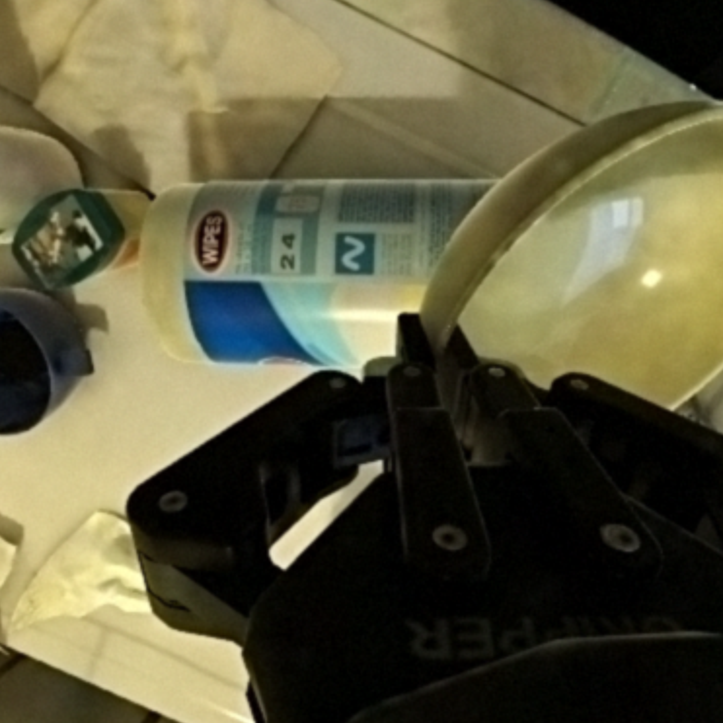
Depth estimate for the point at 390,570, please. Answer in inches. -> About 3.0 in from the camera.
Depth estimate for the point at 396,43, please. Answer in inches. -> About 12.4 in from the camera.
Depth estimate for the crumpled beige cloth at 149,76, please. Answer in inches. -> About 12.9 in from the camera.
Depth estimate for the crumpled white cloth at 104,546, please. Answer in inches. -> About 17.1 in from the camera.
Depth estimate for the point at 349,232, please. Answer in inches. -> About 10.1 in from the camera.
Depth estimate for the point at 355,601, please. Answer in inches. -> About 2.8 in from the camera.
